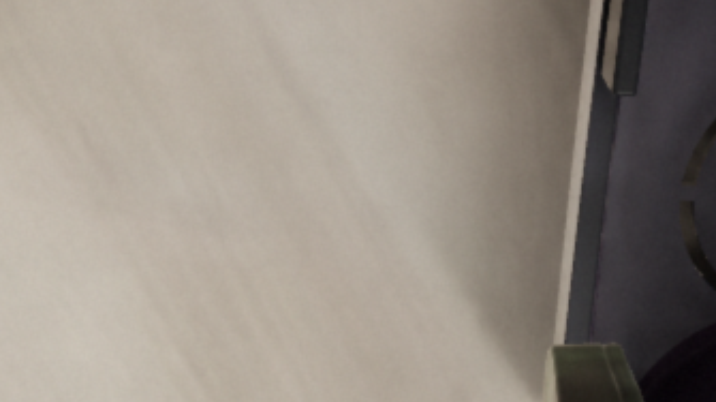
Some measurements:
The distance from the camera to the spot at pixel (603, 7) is 22 cm.
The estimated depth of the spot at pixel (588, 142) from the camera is 22 cm.
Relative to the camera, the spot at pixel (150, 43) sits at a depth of 28 cm.
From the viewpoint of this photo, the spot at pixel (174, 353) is 29 cm away.
